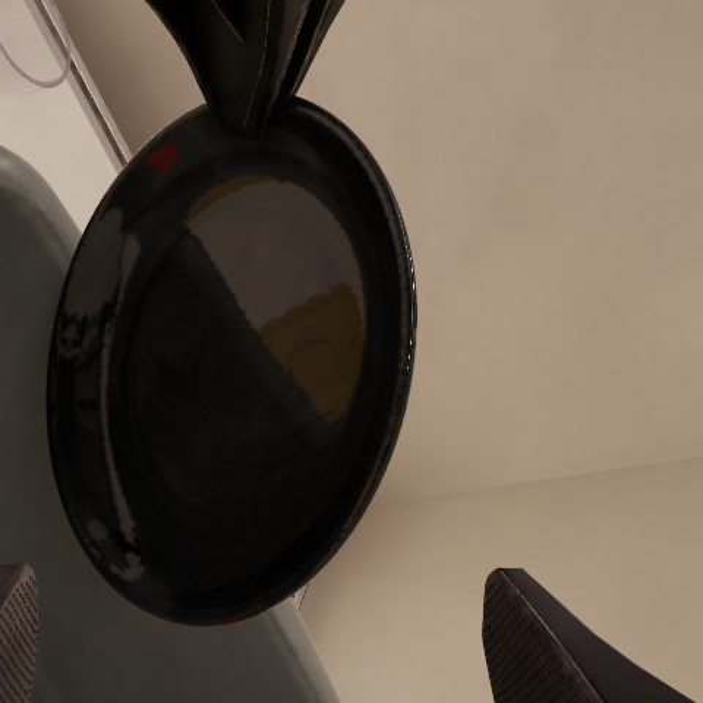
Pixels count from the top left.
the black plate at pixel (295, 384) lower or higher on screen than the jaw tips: Higher.
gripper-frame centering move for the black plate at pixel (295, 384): 14 mm right; 11 mm up.
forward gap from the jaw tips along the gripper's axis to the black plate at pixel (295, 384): 132 mm.
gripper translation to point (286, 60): 11 mm right; 98 mm up; 133 mm forward.
